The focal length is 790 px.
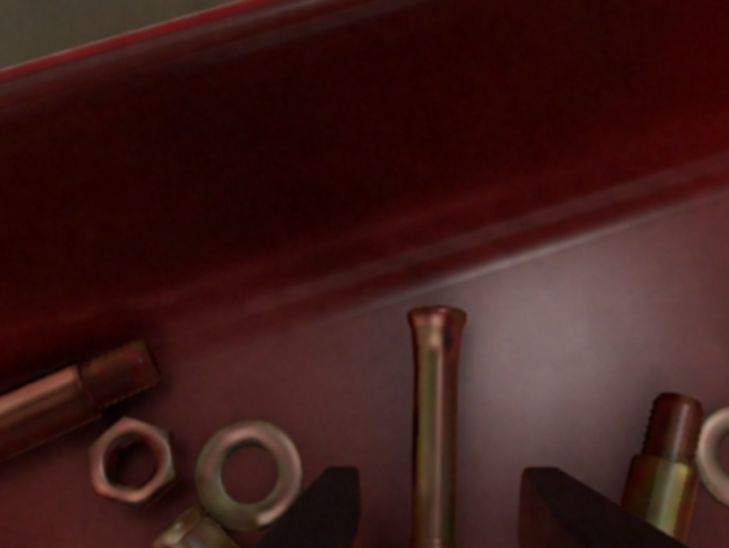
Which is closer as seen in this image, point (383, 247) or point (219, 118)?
point (219, 118)

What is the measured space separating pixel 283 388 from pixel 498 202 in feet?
0.145

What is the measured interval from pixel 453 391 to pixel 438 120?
39 mm

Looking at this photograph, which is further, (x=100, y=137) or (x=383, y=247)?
(x=383, y=247)

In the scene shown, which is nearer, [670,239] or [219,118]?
[219,118]

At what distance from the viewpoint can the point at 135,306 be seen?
0.116m

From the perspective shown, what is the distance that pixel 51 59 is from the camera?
0.087 m

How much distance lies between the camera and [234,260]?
11.5 cm

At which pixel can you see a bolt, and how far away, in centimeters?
(658, 488), 11.0 centimeters

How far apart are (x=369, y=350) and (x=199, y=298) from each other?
2.7 centimetres

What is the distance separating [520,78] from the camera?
106 mm

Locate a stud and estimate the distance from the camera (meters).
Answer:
[433, 404], 0.115 meters

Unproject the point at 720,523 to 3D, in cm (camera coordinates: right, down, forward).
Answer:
(5.3, 3.7, 11.8)

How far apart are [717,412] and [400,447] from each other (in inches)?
1.91

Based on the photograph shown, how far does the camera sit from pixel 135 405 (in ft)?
0.395

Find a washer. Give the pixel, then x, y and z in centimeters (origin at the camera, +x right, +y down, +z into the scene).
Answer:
(228, 509), at (-2.0, 3.5, 11.5)

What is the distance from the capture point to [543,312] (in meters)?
0.127

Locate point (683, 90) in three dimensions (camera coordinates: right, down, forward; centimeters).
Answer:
(4.7, -2.7, 11.8)

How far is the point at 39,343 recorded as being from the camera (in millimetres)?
115

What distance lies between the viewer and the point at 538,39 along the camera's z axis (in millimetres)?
102
